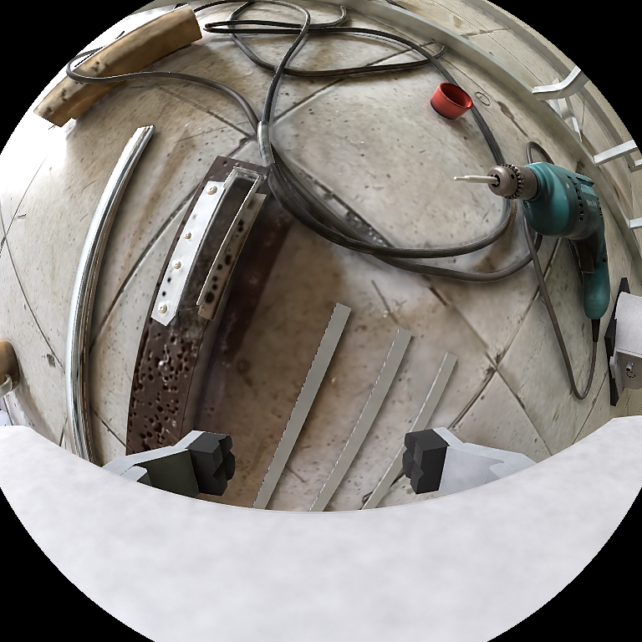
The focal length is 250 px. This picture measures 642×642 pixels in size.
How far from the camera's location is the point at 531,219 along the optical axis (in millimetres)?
167

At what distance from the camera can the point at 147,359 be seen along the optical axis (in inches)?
5.65

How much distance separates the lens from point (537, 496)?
22 mm

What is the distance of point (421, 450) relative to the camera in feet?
0.21

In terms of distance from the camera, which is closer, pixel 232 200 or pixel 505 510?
pixel 505 510

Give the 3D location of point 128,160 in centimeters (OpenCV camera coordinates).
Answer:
(-17.8, -14.9, 14.6)

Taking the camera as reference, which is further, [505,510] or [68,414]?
[68,414]

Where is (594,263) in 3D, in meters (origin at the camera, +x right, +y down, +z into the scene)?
(0.341, -0.071, 0.168)

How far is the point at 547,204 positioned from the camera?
138 mm

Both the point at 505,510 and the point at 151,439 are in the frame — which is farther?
the point at 151,439

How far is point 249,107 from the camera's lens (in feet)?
0.50

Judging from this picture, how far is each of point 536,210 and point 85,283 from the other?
0.42m

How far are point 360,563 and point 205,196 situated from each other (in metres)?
0.18

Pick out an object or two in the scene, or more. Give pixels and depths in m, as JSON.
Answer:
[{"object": "teal electric drill", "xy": [574, 204], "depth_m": 0.123}, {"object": "dark brown beam", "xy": [185, 293], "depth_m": 0.143}, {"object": "dark cable", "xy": [282, 189], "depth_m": 0.146}, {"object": "red plastic cap", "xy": [444, 99], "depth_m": 0.153}, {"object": "shiny metal strip", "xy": [68, 366], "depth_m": 0.152}]

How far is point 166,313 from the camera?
5.50 inches

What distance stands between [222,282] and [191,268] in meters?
0.02

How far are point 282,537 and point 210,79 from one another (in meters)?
0.32

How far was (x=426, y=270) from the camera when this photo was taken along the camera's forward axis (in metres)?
0.18
